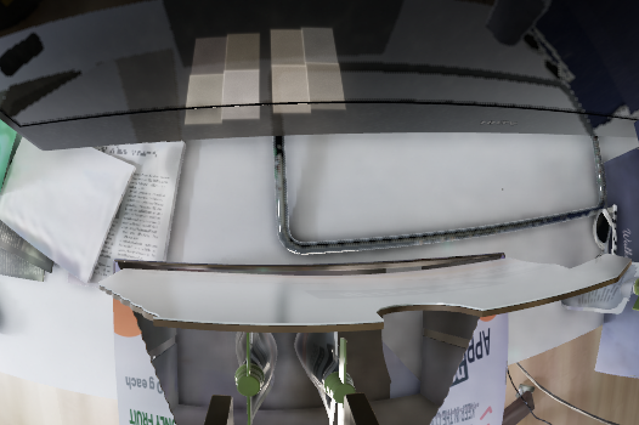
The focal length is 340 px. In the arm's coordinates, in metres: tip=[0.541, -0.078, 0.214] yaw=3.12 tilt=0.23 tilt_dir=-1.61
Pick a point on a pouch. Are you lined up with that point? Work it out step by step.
Pouch: at (248, 380)
Spot straight below the gripper: (276, 331)
Offset right in the picture ≈ -0.018 m
Offset up in the picture ≈ -0.005 m
Picture right, in the arm's axes = (cos(yaw), sin(yaw)) = (cos(3.12), sin(3.12)) = (-1.000, 0.022)
Picture up, in the arm's axes = (-sin(yaw), cos(yaw)) = (-0.022, -1.000)
Move = offset right · picture right + offset up · picture up = -0.018 · (-1.000, 0.022) + (-0.005) · (-0.022, -1.000) = (0.018, 0.005) m
Target = tip + move = (0.541, -0.078) + (0.018, 0.005) = (0.559, -0.073) m
Distance to move = √(0.018² + 0.005²) = 0.019 m
Lined up (within 0.02 m)? 0.019 < 0.02, so yes
